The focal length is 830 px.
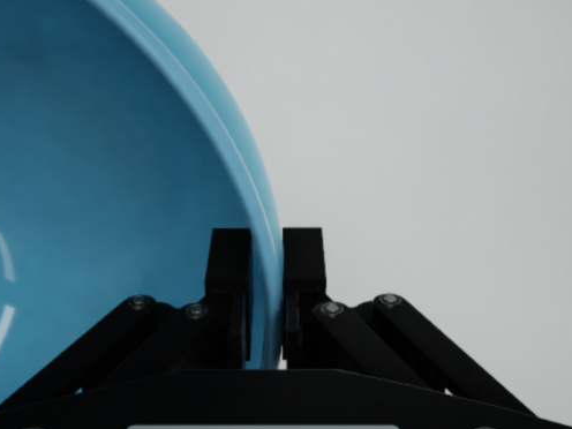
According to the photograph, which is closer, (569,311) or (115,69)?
(115,69)

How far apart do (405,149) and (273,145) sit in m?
0.056

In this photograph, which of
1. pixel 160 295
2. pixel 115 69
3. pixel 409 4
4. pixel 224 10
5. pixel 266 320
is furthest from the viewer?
pixel 409 4

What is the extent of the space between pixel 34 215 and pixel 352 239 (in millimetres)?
145

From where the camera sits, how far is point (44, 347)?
0.740ft

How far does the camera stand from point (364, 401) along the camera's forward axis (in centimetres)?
11.5

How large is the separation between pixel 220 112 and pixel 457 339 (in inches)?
9.04

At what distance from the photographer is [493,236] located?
1.147 ft

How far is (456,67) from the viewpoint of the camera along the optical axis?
0.353m

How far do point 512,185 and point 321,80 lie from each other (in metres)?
0.095

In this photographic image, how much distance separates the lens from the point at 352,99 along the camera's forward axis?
339 millimetres

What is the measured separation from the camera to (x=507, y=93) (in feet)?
1.177

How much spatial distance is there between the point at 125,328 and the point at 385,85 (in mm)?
231

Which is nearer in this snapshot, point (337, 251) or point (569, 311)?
point (337, 251)

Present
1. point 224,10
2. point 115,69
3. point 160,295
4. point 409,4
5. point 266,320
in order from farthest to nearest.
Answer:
point 409,4, point 224,10, point 160,295, point 115,69, point 266,320

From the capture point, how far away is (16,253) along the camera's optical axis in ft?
0.748

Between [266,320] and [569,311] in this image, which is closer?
[266,320]

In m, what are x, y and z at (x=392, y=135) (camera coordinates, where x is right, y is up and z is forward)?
(0.044, 0.033, 0.342)

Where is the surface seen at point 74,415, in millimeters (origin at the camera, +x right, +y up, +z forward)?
(-29, -27, 113)

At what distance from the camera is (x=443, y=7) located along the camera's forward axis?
1.164ft

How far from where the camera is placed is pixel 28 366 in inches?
8.82

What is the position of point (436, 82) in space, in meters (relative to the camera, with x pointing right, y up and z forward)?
(0.064, 0.056, 0.350)
